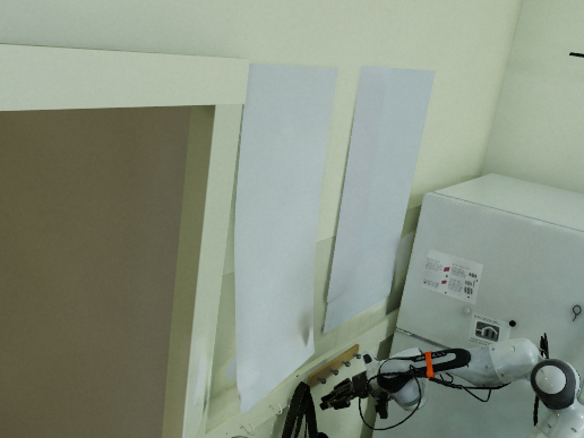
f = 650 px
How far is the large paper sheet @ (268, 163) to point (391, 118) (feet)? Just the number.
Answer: 2.1
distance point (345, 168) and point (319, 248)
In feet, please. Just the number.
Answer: 0.8
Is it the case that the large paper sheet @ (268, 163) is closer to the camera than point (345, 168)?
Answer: Yes
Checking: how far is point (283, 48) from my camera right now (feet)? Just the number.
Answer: 4.8
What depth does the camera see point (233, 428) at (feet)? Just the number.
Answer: 5.6
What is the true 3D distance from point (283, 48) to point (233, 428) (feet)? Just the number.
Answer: 3.2
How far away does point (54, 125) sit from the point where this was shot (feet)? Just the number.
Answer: 5.9
